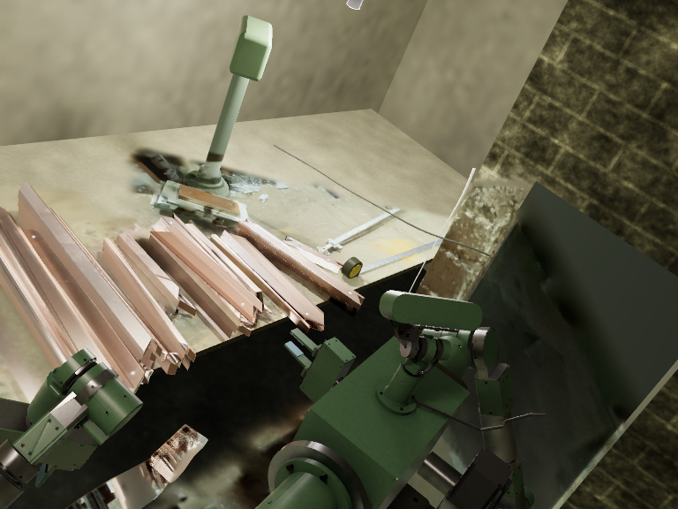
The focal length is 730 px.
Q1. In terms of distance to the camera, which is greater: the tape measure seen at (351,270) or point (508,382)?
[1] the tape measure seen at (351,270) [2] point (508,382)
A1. 1

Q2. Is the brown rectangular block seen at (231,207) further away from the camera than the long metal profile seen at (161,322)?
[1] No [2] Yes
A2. 2

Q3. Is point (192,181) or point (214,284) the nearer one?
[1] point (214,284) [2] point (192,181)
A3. 1

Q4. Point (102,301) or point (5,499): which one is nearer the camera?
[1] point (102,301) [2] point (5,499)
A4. 2

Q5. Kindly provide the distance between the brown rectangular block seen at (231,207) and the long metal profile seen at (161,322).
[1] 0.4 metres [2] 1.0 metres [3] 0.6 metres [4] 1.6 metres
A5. 3

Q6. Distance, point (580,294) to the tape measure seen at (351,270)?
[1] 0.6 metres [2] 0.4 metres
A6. 1

